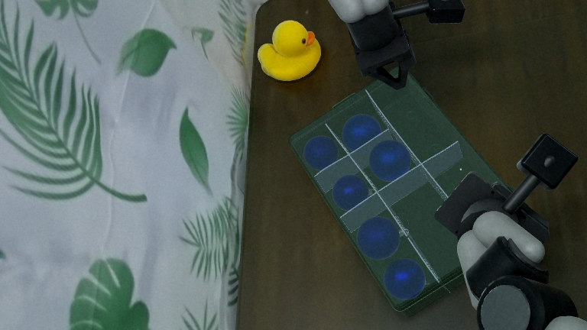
Q1. Can you measure the yellow rubber duck at [291, 58] to the point at [498, 250]?
Options: 1134mm | 552mm
A1. 552mm

Q2. Can you measure the point at [291, 25] to the point at [538, 163]?
Options: 298mm | 808mm | 181mm | 491mm
A2. 491mm

Q3. Can you measure the point at [480, 288] to the point at [537, 325]?
Options: 84mm | 49mm | 143mm
A3. 84mm

Q4. Can you measure the point at [461, 209] to the point at [541, 321]?
Options: 209mm | 53mm | 105mm | 27mm
A4. 209mm

